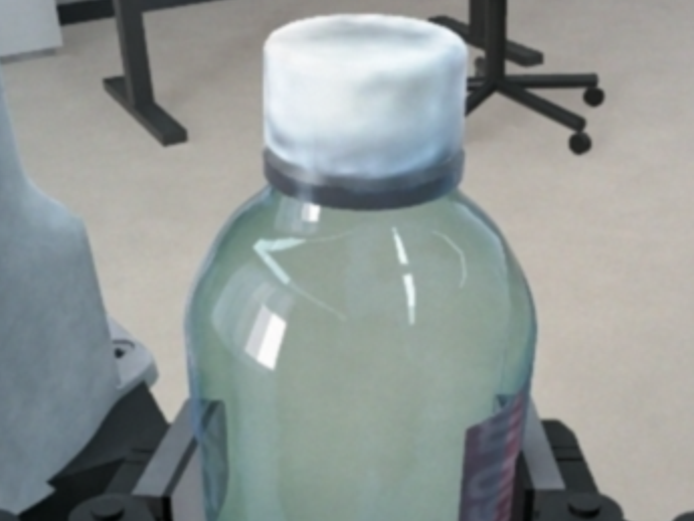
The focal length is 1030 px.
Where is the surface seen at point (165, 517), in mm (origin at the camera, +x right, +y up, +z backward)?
(-29, -42, -166)

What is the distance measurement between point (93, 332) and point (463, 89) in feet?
0.941

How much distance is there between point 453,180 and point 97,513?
7.4 cm

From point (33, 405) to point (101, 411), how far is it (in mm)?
40

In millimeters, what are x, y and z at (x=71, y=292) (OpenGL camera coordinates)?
(-106, -12, -395)

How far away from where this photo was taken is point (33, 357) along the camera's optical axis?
14.83 inches

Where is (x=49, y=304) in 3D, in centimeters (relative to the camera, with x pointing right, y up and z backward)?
(-11.1, -1.6, -38.3)

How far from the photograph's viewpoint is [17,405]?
371 millimetres

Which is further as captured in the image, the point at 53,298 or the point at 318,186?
the point at 53,298

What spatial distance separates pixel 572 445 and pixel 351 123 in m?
0.079

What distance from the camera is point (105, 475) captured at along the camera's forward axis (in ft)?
1.286

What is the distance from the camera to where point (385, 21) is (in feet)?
0.533

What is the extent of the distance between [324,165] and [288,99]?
11 mm

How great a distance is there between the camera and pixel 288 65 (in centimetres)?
14.6

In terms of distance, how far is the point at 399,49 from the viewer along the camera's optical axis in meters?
0.149

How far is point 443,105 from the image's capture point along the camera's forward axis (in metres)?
0.148

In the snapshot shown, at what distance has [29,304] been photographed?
1.226 ft

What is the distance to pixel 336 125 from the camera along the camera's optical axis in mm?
145

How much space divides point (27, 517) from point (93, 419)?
0.146 feet
